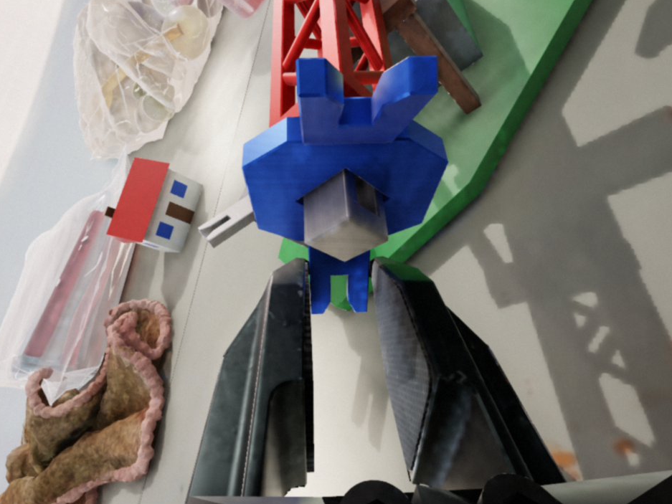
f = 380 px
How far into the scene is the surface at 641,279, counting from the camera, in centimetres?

It's 10.1 cm away.

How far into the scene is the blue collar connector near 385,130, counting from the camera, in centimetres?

It's 5.5 cm away.

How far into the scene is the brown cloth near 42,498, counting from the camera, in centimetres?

It's 27.6 cm away.

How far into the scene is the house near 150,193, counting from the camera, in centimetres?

It's 30.7 cm away.

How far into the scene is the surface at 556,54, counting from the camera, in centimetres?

It's 13.5 cm away.

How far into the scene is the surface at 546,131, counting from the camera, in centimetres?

It's 13.2 cm away.

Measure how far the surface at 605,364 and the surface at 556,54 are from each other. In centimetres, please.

That's roughly 10.4 cm.

